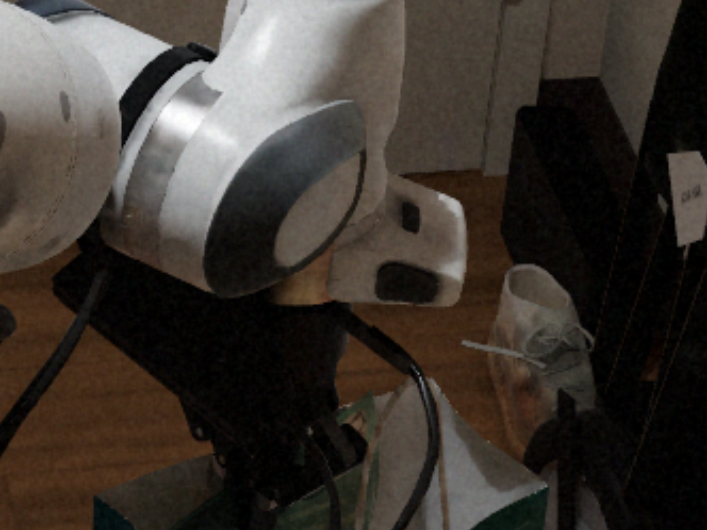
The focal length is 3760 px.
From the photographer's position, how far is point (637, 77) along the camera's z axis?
378.1 cm

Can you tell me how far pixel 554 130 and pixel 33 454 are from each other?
0.63 meters

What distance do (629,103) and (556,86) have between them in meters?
0.11

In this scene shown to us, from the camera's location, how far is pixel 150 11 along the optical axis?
3.71 m

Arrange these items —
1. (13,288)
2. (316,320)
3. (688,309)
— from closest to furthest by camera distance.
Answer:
1. (316,320)
2. (688,309)
3. (13,288)

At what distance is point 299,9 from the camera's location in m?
1.70

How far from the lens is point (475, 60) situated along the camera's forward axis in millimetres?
3845

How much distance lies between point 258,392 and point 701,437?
1.57 metres

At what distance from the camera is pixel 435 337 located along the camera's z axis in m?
3.72

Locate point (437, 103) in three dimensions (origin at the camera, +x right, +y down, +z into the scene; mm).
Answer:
(86, -166, 3868)

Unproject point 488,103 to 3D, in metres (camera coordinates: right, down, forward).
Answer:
(0.140, -0.168, 3.899)

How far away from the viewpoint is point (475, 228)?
12.695 ft

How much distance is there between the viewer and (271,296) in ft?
5.92

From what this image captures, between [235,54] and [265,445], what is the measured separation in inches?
10.58

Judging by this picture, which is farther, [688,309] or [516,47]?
[516,47]

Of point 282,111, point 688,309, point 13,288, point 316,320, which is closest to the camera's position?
point 282,111

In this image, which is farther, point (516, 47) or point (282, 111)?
point (516, 47)

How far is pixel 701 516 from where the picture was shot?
10.509ft

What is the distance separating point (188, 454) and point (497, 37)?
59.0cm

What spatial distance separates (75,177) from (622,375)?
6.087 feet

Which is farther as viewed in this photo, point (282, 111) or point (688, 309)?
point (688, 309)

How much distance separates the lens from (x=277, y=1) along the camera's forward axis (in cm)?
170.6

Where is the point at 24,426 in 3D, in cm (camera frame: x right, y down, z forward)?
(-31.2, 15.3, 356.6)
